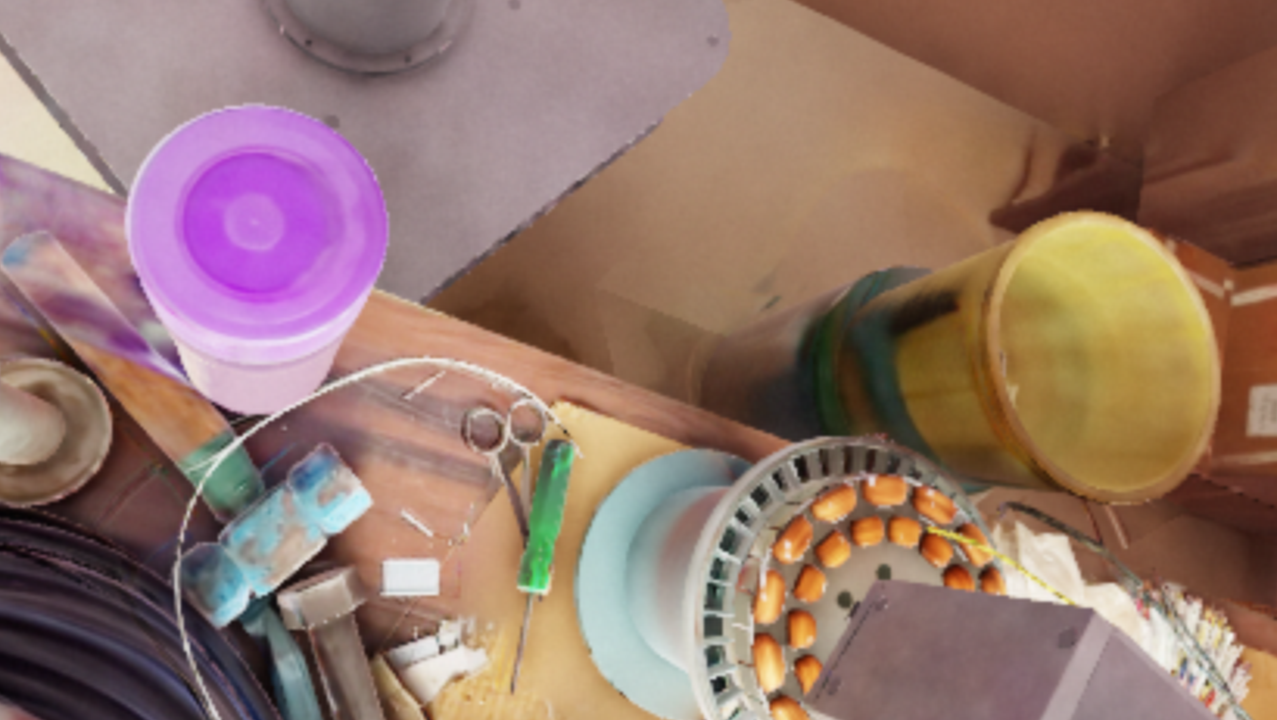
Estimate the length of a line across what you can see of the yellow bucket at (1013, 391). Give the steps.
Actual size ≈ 25.4 cm
Edge pixels: (1012, 488), (1053, 215)
Size in pixels = √((1053 - 1012)² + (488 - 215)²) = 276 px
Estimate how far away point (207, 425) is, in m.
0.48
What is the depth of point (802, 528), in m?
0.39
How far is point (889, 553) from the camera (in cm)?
40.4
